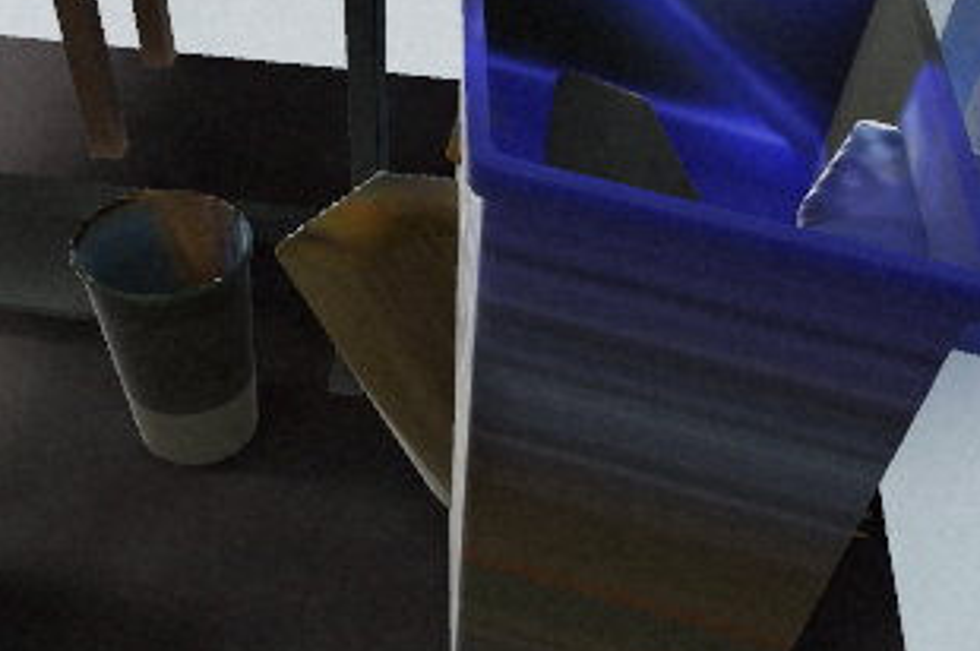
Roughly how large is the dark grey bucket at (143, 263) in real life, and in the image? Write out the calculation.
True size ≈ 35.0 cm
Edge pixels: (159, 189), (168, 460)
Size in the image = sqrt((168 - 159)^2 + (460 - 189)^2) = 271 px
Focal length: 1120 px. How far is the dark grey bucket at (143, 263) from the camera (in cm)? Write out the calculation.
Depth = focal length * true size / size in the image = 1120 * 35.0 / 271 = 144.6 cm
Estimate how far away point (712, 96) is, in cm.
112.9
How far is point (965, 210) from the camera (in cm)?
74.3
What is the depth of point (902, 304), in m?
0.712
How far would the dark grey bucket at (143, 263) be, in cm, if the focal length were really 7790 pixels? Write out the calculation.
Depth = focal length * true size / size in the image = 7790 * 35.0 / 271 = 1006.1 cm
